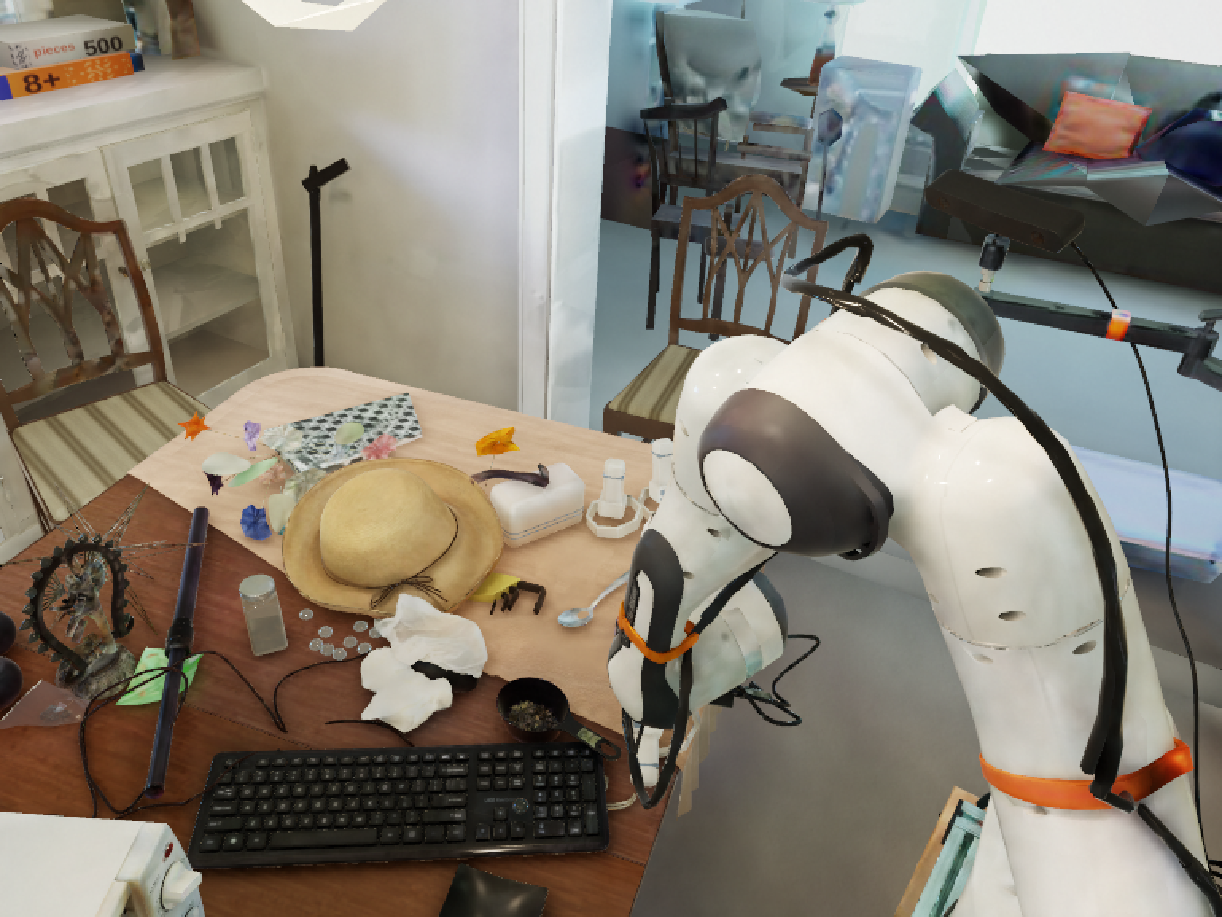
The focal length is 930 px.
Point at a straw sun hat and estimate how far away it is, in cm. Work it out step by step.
Position in the image: (389, 529)
Opposite edges: (283, 537), (504, 537)
Size in pixels = 504 - 283 = 221 px
Physical size ≈ 32.4 cm
Distance = focal length · physical size / size in pixels = 930 · 32.4 / 221 = 136.3 cm
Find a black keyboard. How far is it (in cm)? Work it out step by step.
Position in the image: (341, 814)
Opposite edges: (199, 811), (606, 798)
Size in pixels = √((606 - 199)² + (811 - 798)²) = 407 px
Physical size ≈ 45.0 cm
Distance = focal length · physical size / size in pixels = 930 · 45.0 / 407 = 102.8 cm
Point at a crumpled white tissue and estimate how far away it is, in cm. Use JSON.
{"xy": [398, 690], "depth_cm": 117.8}
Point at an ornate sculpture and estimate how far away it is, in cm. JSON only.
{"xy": [104, 664], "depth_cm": 117.1}
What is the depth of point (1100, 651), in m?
0.513
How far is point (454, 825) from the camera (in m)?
1.033
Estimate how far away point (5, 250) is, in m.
2.217
